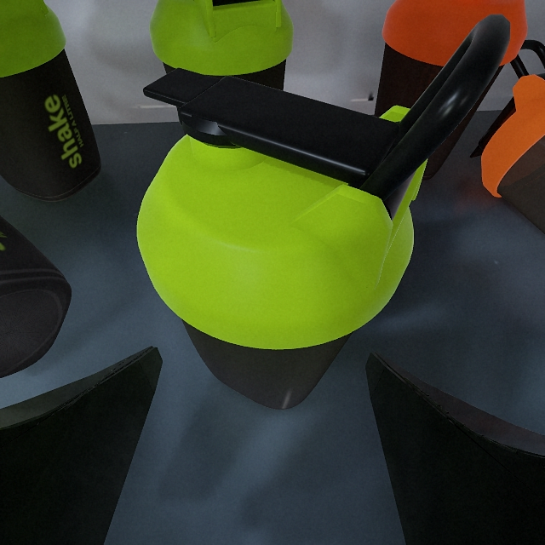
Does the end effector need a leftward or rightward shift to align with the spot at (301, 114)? My answer: right.
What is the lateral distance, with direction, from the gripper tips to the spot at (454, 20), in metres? My estimate is 0.101 metres to the right.
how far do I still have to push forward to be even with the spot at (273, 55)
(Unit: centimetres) I'd say 14.7 centimetres.
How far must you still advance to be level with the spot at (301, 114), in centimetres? 0.8 centimetres along the approach axis.
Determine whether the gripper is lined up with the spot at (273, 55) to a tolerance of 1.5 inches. no
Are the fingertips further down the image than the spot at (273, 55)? Yes.
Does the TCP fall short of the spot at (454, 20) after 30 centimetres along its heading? no
